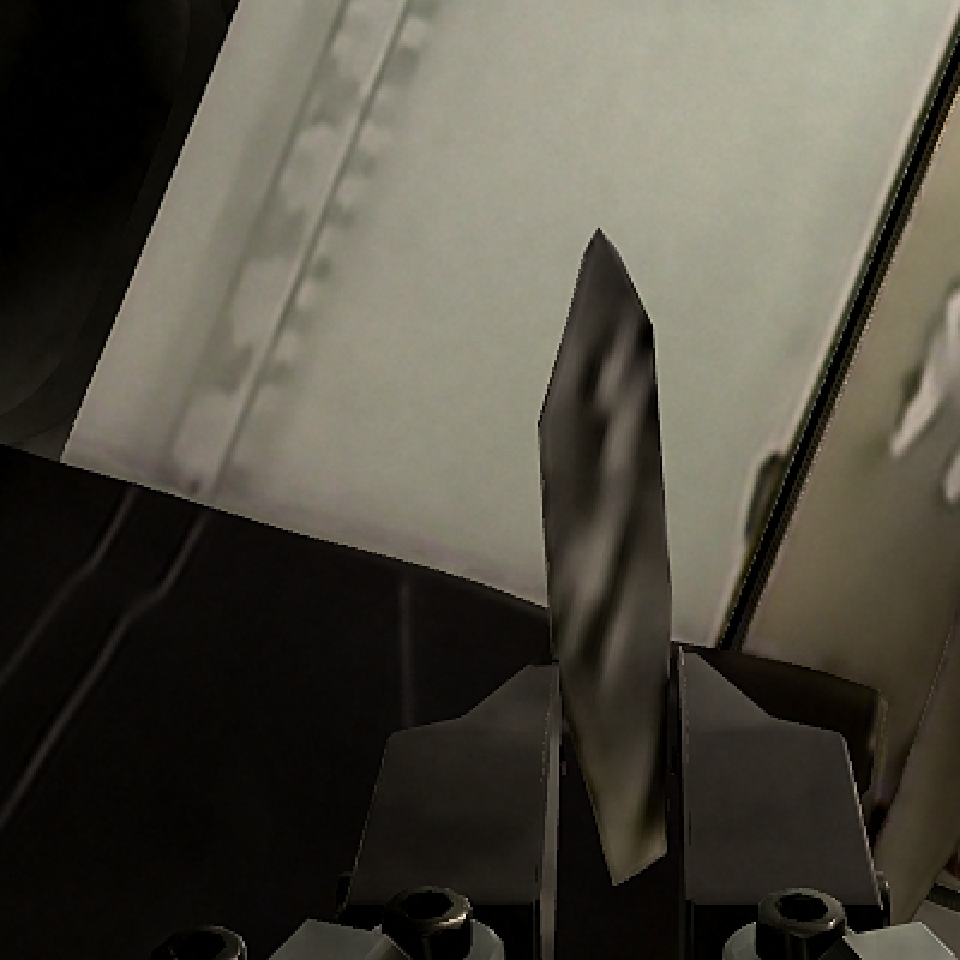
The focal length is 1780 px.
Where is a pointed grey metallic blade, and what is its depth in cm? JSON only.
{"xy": [625, 560], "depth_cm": 16.5}
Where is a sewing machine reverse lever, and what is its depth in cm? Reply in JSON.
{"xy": [920, 834], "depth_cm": 23.8}
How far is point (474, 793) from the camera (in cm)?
12.8
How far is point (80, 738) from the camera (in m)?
0.30
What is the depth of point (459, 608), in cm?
31.2
